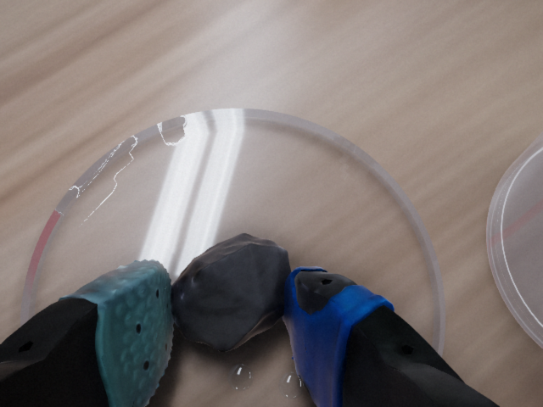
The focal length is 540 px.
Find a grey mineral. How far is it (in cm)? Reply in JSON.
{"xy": [256, 271], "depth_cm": 10.9}
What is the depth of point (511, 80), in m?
0.143
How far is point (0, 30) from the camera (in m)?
0.147
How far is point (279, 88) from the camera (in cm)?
14.2
